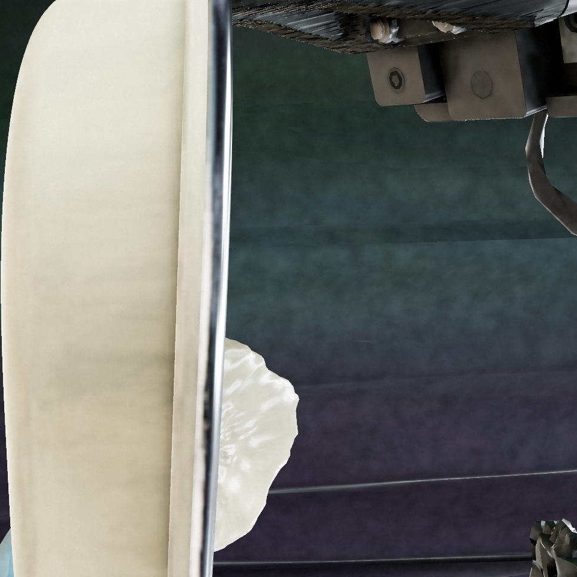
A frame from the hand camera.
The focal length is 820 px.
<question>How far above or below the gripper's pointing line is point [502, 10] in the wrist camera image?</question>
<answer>up: 5.7 cm</answer>
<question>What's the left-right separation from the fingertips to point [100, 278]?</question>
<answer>left: 1.5 cm</answer>
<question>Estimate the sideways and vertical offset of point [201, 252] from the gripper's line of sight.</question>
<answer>left: 0.2 cm; up: 3.7 cm</answer>
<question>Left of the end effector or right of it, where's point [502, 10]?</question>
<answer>right</answer>
